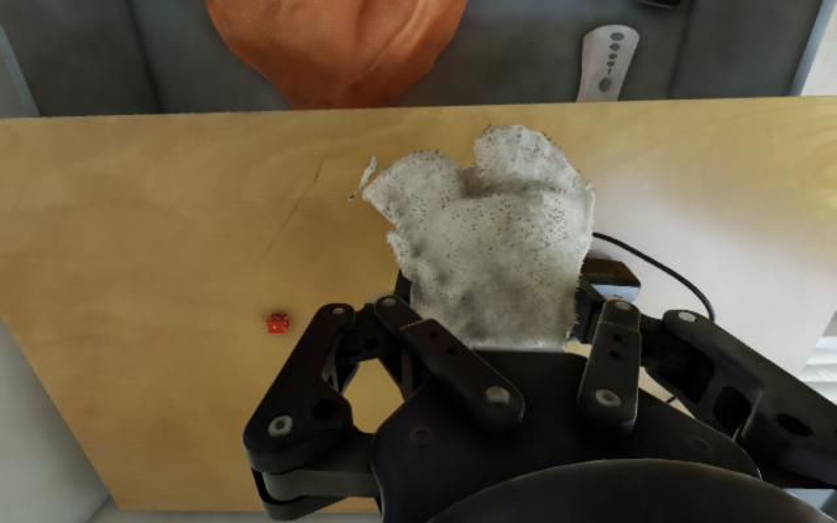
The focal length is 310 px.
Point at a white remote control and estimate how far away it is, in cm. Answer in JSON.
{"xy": [598, 85], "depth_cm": 39.2}
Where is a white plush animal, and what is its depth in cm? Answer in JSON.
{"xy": [488, 222], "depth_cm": 11.9}
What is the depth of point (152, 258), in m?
0.28
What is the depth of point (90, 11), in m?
0.35
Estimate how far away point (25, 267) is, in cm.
28.6
